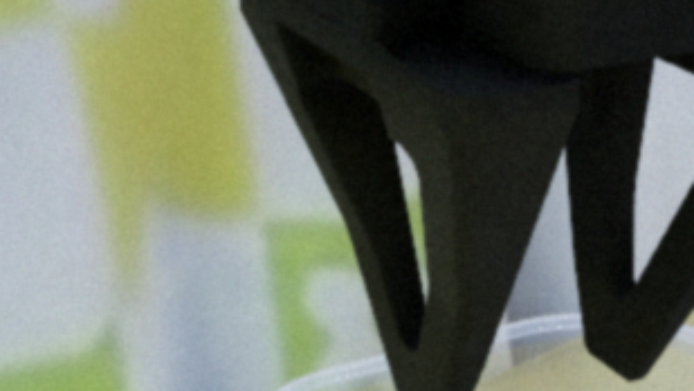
Find the distance between the point at 214,1 and the camera.
0.36 m
Distance, the point at 553,7 to the point at 52,198?
0.16 m
please estimate depth for the point at 52,198
0.31 m
Which sits in front relative to the camera, the point at 225,237 or the point at 553,7?
the point at 553,7
From the point at 225,237, how far is the point at 214,1?
0.06 m
